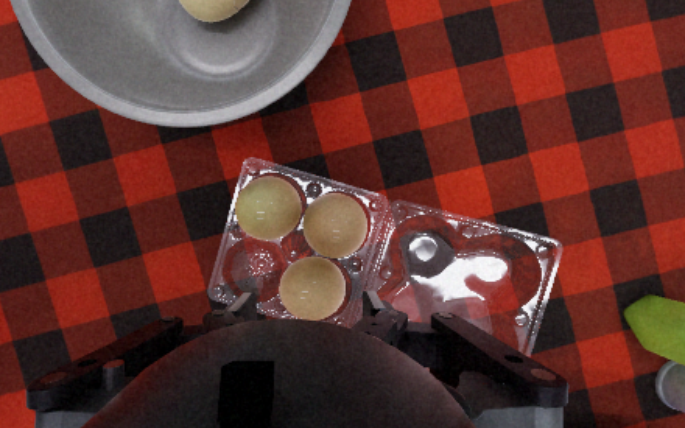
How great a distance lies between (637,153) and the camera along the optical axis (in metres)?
0.284

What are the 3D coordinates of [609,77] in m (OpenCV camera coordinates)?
(0.211, -0.109, 0.281)

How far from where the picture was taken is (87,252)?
0.799 ft

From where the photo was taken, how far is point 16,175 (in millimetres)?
238

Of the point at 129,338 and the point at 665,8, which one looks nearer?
the point at 129,338

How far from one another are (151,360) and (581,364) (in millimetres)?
323

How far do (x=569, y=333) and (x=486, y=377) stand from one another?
24.0 centimetres

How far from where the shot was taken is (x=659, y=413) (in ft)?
0.945

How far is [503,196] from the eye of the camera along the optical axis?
0.898 ft

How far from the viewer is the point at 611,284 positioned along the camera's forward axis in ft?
0.928

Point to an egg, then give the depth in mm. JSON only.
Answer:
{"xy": [299, 290], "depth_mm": 195}

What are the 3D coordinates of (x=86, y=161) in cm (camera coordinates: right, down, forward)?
(-20.4, -4.1, 24.3)

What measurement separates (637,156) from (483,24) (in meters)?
0.165

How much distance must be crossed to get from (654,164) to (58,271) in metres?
0.488

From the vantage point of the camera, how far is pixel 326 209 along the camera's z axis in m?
0.201

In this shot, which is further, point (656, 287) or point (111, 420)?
point (656, 287)

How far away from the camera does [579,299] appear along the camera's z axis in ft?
0.921

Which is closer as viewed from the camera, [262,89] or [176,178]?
[262,89]
